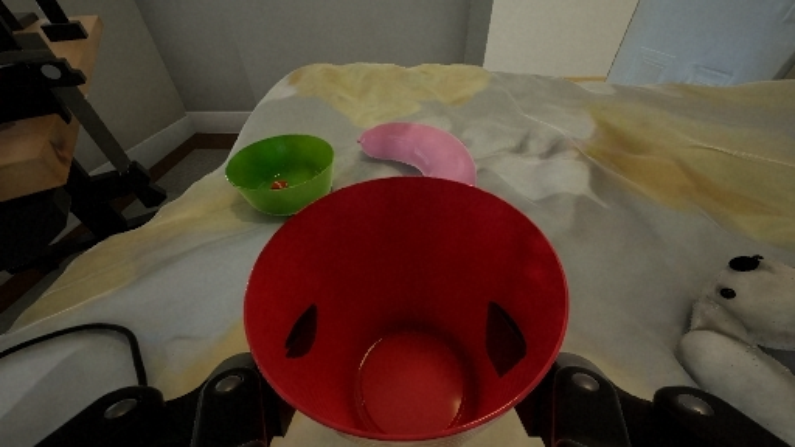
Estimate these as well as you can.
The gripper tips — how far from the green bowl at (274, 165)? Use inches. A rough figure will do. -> That's about 13 in.
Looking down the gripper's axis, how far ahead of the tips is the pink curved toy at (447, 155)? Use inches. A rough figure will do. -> Estimated 8 in.
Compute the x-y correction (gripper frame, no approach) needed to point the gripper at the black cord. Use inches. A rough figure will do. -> You'd go 8 in to the left and 2 in down.
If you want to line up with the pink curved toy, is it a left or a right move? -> Easy: right.
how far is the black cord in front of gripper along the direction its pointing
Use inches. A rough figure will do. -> Still 3 in.
